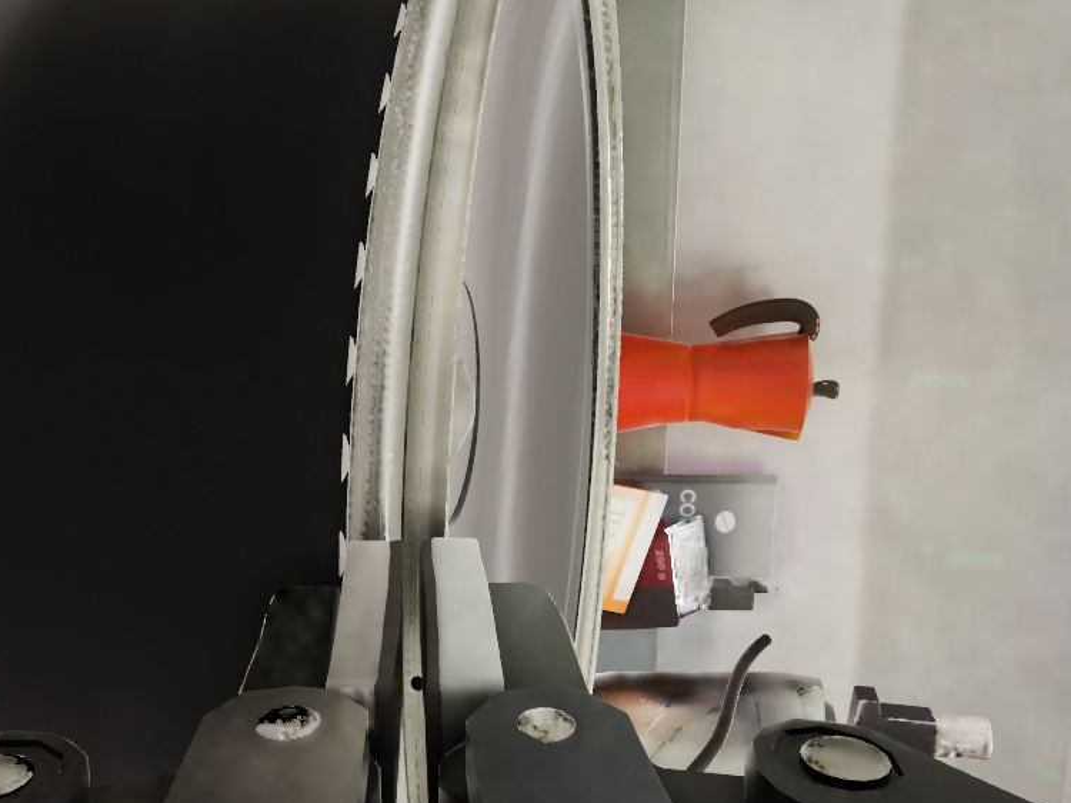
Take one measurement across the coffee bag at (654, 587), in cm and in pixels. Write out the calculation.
Real size ≈ 9.2 cm
Edges: (651, 540), (657, 628)
Size in pixels = √((657 − 651)² + (628 − 540)²) = 88 px
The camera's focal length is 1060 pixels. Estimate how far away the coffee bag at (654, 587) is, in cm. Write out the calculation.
Depth = focal length × real size / size in pixels = 1060 × 9.2 / 88 = 110.8 cm
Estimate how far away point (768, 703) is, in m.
0.885
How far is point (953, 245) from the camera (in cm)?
101.6
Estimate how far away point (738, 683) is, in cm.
89.3
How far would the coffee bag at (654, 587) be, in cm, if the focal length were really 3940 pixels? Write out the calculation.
Depth = focal length × real size / size in pixels = 3940 × 9.2 / 88 = 411.9 cm
